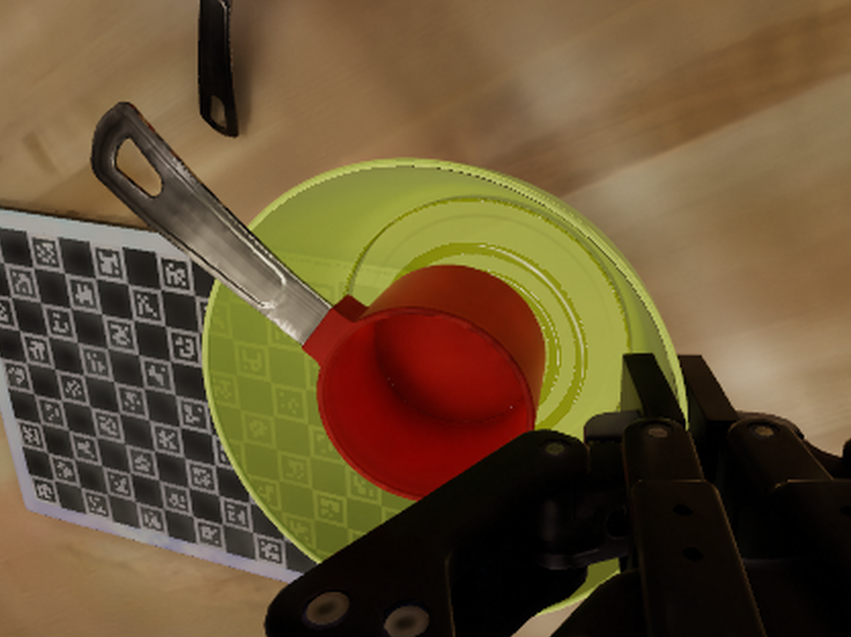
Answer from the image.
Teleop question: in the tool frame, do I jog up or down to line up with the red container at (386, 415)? Down.
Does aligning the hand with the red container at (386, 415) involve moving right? Nope.
